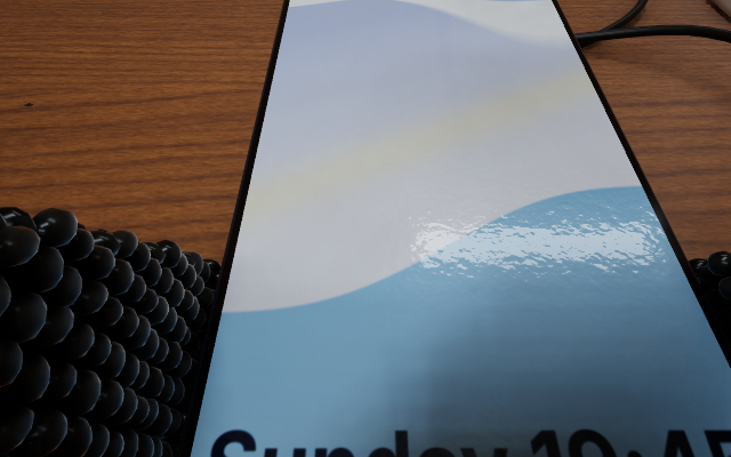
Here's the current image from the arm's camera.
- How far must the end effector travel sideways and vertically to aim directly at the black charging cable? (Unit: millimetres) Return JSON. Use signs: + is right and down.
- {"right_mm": 110, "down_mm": -48}
